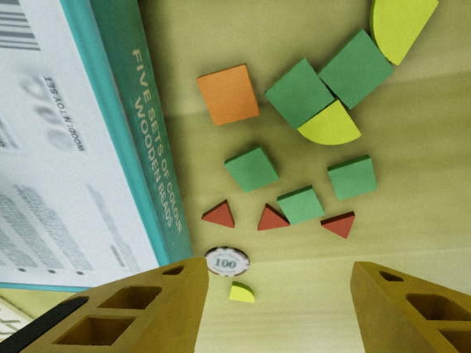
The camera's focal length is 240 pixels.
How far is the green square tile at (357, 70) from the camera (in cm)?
11.8
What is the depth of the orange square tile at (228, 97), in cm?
11.8
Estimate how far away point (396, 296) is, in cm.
6.1
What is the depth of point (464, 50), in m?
0.112
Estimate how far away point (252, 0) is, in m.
0.103
